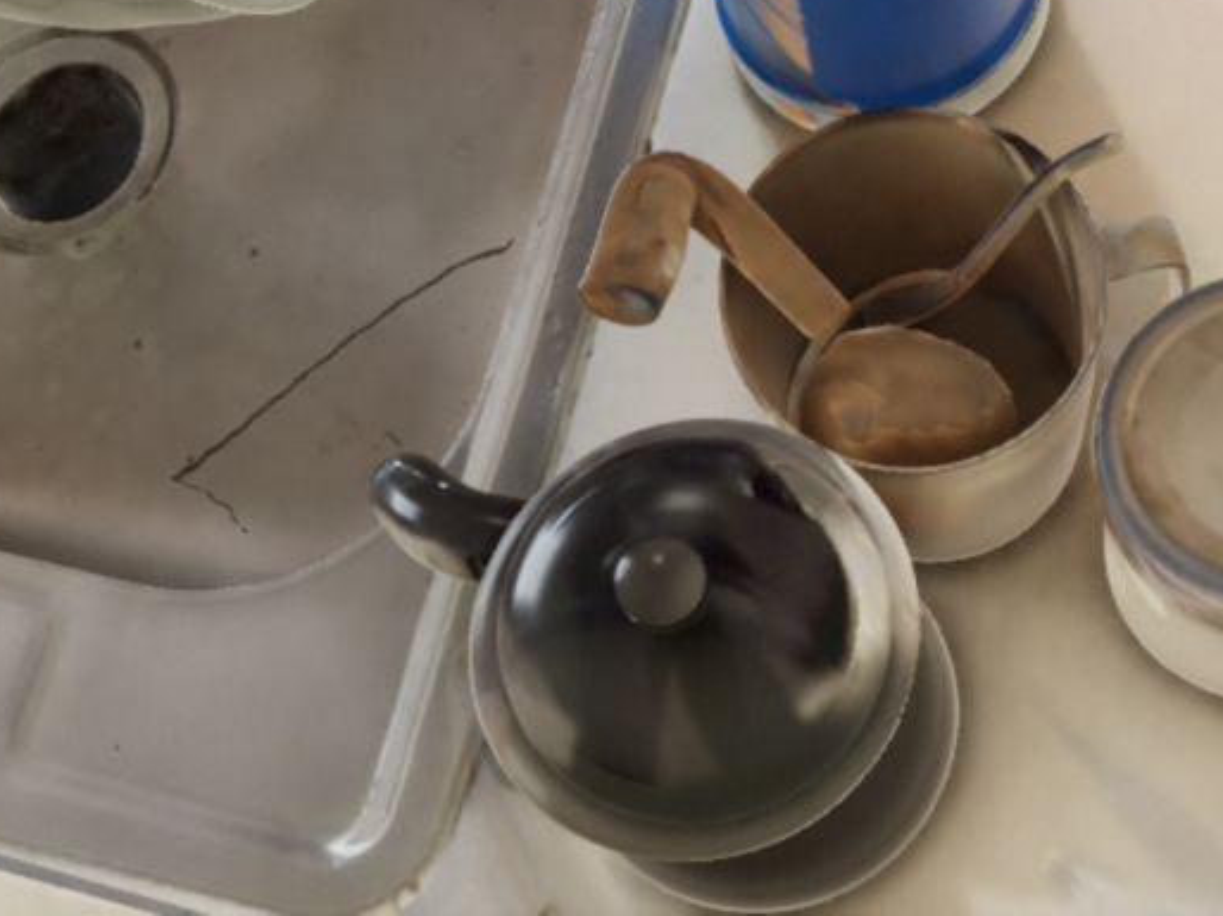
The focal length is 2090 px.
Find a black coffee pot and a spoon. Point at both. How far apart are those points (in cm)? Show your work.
Black coffee pot: at (776, 603), depth ≈ 51.9 cm
Spoon: at (971, 267), depth ≈ 63.1 cm
Gap in the image plane ≈ 10.9 cm
Depth gap = 63.1 − 51.9 = 11.2 cm
Distance = √(gap in the image plane² + depth gap²) = √(10.9² + 11.2²) = 15.6 cm
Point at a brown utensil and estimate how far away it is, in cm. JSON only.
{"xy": [674, 193], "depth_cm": 58.5}
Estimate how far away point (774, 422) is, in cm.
59.8
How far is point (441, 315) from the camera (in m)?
0.880
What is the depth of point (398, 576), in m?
0.709
